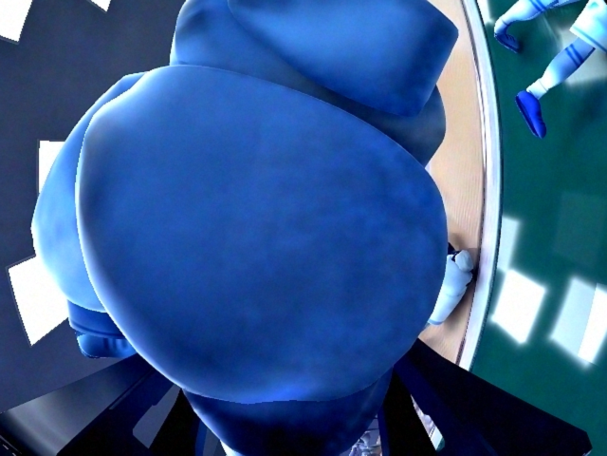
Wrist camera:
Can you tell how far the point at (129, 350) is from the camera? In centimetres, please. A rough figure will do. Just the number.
22
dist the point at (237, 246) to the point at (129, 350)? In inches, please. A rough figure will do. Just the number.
11
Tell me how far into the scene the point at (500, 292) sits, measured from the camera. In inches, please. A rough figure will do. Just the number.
16
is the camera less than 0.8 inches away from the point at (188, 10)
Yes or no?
no
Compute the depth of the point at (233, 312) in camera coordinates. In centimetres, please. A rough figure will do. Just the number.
3
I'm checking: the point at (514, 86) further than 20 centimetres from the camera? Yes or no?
yes
